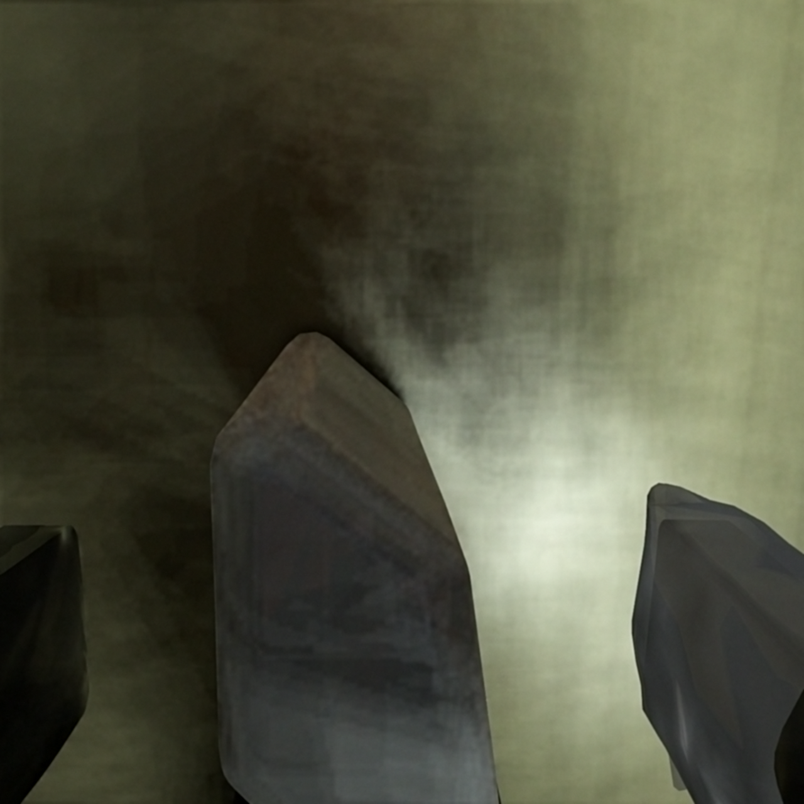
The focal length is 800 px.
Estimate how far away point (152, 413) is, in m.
0.150
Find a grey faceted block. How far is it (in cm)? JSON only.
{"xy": [325, 591], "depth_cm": 7.0}
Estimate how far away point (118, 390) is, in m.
0.149
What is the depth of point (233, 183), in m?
0.143
